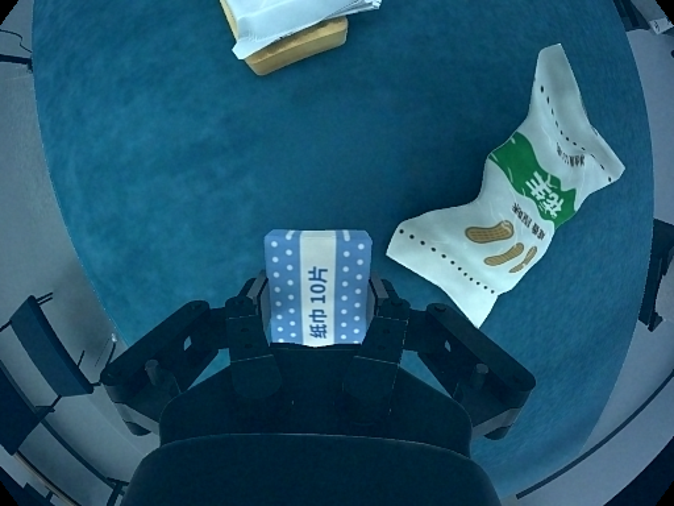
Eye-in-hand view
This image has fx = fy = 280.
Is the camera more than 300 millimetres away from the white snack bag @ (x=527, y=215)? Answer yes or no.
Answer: No
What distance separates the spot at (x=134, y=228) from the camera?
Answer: 195 millimetres
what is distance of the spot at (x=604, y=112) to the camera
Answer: 166 millimetres
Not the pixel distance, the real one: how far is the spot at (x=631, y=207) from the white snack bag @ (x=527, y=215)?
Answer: 234 millimetres
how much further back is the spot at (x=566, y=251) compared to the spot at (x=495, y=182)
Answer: 61 millimetres
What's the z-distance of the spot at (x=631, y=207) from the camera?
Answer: 198 millimetres
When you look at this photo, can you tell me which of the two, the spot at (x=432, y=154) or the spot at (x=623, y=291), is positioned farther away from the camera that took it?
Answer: The spot at (x=623, y=291)
